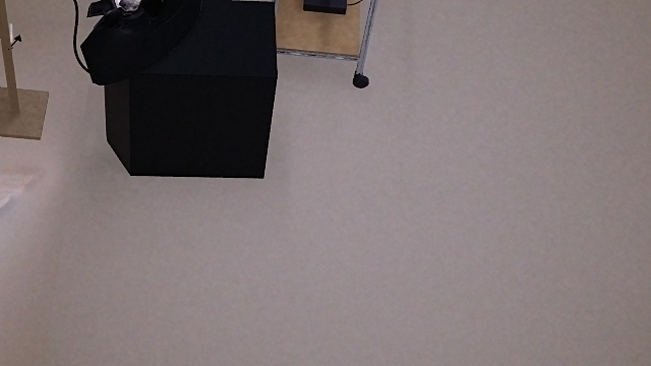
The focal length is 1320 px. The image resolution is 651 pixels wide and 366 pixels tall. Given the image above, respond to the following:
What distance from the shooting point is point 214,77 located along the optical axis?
366.5cm

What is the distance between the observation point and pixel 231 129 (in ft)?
12.71

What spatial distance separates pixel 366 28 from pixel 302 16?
270 mm

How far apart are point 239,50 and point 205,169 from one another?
1.589ft

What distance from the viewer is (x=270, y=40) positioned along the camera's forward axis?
3.74 metres

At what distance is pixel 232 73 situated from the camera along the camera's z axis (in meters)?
3.66

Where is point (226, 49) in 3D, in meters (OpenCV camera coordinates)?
(-0.279, -0.376, 3.706)

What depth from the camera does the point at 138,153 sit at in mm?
3950

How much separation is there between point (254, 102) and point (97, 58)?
0.46 metres

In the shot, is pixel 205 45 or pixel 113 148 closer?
pixel 205 45

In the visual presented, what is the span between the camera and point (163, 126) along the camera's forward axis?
12.613 feet

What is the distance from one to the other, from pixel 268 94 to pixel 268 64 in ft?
0.30

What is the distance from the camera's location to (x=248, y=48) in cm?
371.7

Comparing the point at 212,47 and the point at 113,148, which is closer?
the point at 212,47

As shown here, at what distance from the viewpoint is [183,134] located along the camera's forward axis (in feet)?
12.74

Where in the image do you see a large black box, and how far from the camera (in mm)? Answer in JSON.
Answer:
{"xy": [200, 93], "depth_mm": 3720}

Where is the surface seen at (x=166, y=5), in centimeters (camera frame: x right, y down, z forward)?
(-45.0, -50.2, 373.0)
